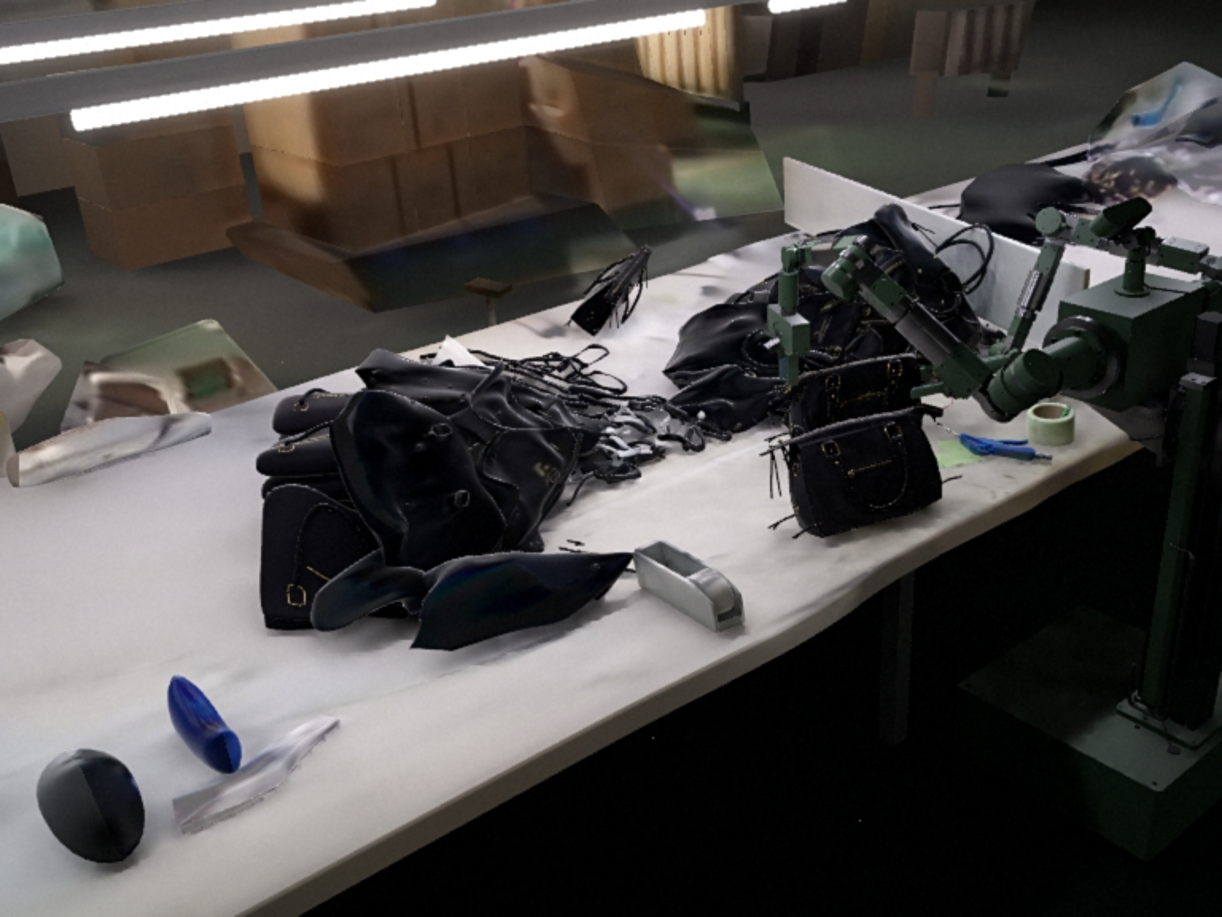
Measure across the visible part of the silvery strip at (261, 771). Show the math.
True span ≈ 28.8 cm
Edges: (176, 821), (329, 733)
Span in pixels = sqrt((329 - 176)^2 + (821 - 733)^2) = 177 px
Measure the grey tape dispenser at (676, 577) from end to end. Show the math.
True span ≈ 25.5 cm
Edges: (633, 551), (746, 619)
Span in pixels = sqrt((746 - 633)^2 + (619 - 551)^2) = 132 px
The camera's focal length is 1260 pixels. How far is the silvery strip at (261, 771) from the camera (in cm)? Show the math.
Distance = focal length * true span / span in pixels = 1260 * 28.8 / 177 = 205.0 cm
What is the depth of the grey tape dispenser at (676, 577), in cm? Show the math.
Distance = focal length * true span / span in pixels = 1260 * 25.5 / 132 = 243.4 cm
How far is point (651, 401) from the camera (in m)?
3.23
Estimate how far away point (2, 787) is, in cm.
204.6
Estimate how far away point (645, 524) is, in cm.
271.6
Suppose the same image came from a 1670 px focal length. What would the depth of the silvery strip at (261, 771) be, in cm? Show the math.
Distance = focal length * true span / span in pixels = 1670 * 28.8 / 177 = 271.7 cm
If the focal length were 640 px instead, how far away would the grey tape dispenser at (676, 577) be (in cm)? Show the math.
Distance = focal length * true span / span in pixels = 640 * 25.5 / 132 = 123.6 cm
